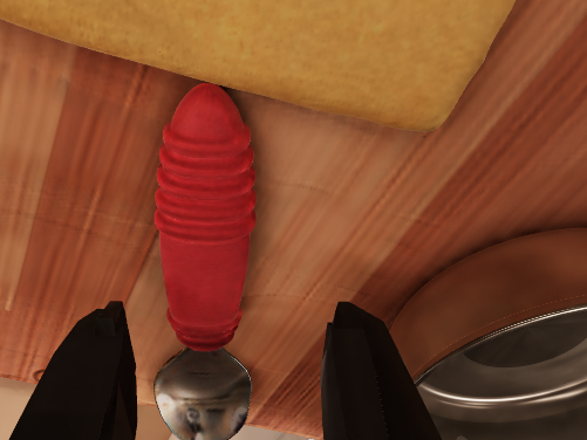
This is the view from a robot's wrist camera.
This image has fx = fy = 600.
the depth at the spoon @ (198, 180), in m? From the lens, the spoon @ (198, 180) is about 0.125 metres away.
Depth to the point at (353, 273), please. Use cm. The point at (353, 273) appears at a camera distance of 16.7 centimetres.
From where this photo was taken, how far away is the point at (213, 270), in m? The estimated depth of the point at (213, 270) from the camera is 0.139 metres.
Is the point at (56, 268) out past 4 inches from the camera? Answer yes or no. Yes.
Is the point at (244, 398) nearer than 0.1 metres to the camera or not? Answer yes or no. No.
